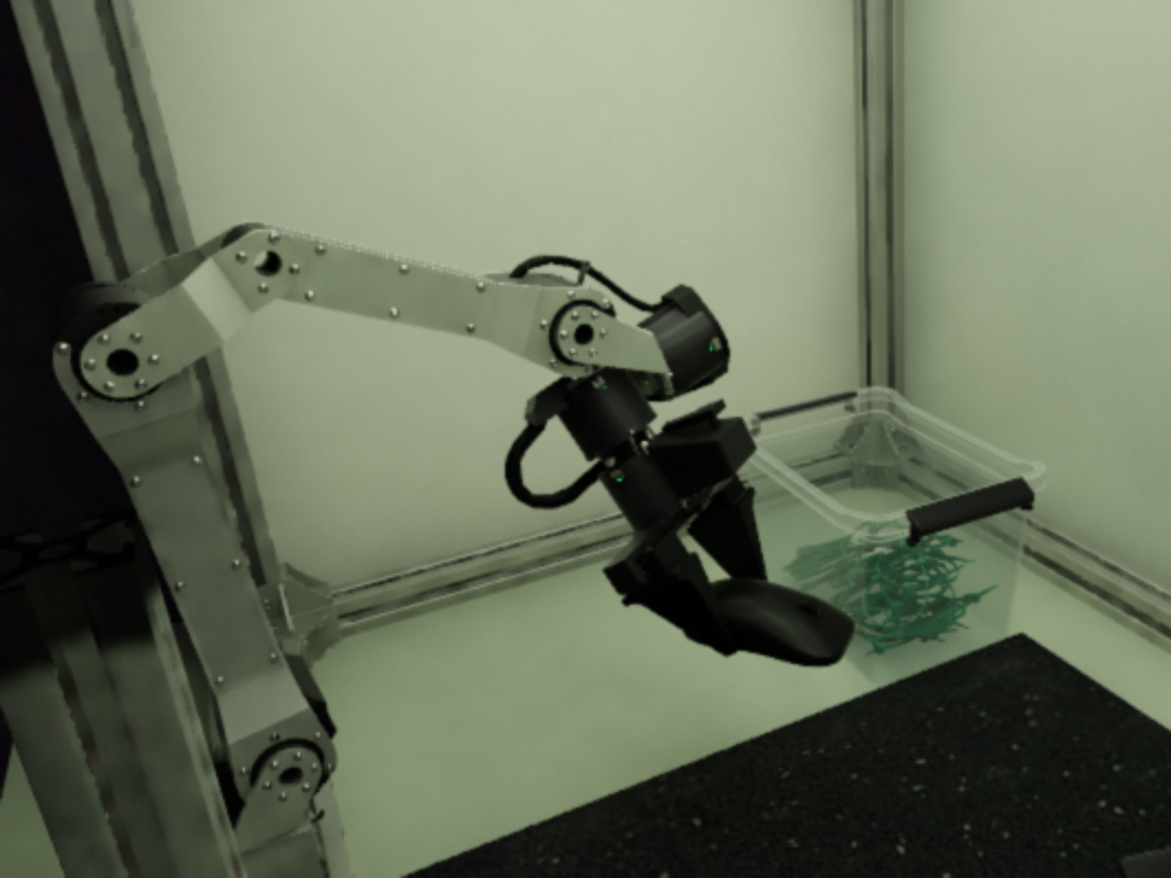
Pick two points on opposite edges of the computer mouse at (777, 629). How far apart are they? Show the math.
Physical span ~ 5.1 cm
Edges: (770, 657), (788, 587)
Apparent span = sqrt((788 - 770)**2 + (657 - 587)**2) = 72 px
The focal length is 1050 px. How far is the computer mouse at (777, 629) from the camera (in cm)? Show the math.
Depth = focal length * physical span / apparent span = 1050 * 5.1 / 72 = 74.4 cm
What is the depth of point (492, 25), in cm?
97.0
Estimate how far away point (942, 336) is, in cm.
117.8
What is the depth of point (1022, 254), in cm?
103.2
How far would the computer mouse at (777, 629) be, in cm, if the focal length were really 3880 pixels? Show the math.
Depth = focal length * physical span / apparent span = 3880 * 5.1 / 72 = 274.8 cm
